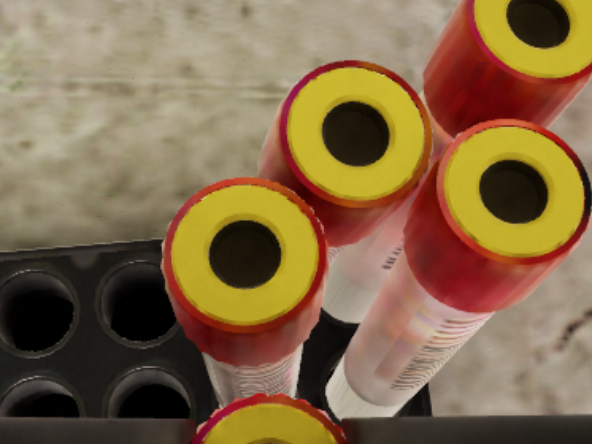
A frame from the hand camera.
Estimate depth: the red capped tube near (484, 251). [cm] 9.5 cm
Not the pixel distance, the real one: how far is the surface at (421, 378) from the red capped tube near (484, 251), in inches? 2.0 in
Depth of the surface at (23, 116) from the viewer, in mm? 209 mm
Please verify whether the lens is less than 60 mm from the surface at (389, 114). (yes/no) No
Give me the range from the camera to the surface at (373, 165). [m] 0.098 m
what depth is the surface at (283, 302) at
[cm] 9.2 cm
